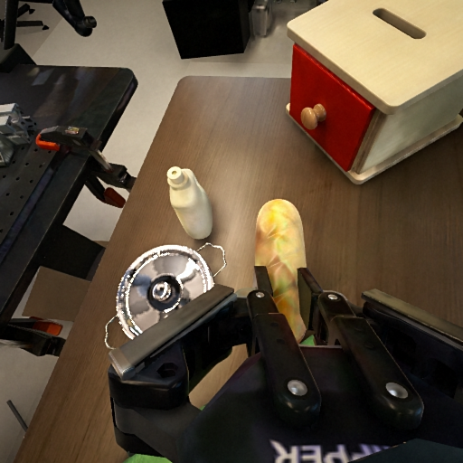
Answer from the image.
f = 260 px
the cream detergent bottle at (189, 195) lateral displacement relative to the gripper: 7.1 centimetres left
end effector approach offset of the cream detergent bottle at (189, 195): 8.6 centimetres
